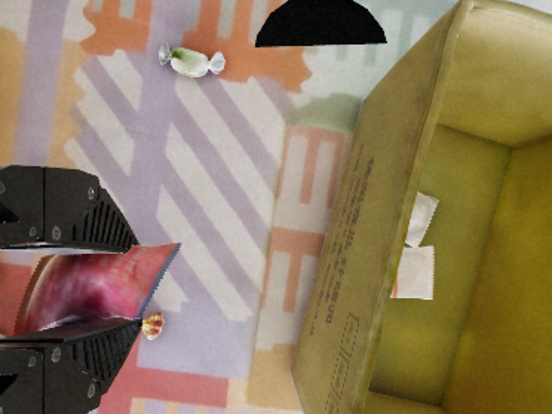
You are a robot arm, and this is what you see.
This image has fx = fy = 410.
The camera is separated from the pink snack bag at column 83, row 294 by 16.4 cm.
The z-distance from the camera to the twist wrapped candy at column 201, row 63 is 32.1 cm.
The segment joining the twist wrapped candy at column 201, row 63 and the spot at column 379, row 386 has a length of 29.3 cm.
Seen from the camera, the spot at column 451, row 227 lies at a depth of 33.7 cm.
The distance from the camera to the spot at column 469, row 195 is 34.0 cm.
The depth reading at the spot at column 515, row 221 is 31.1 cm.
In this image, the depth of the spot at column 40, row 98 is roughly 32.2 cm.
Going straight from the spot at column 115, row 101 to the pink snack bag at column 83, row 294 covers 20.5 cm.
